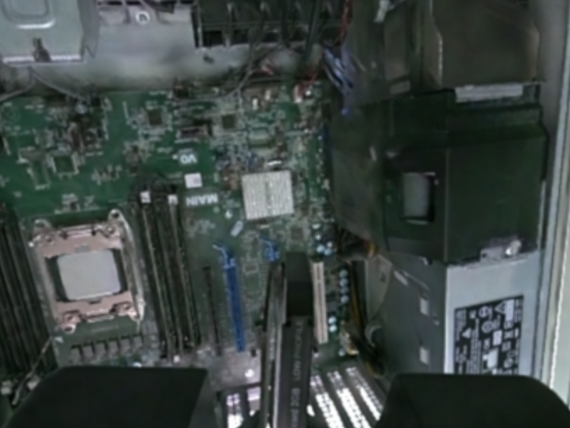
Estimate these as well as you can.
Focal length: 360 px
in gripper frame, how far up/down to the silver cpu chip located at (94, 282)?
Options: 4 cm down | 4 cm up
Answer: 4 cm down
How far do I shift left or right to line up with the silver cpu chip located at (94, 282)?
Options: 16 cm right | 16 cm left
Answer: 16 cm left
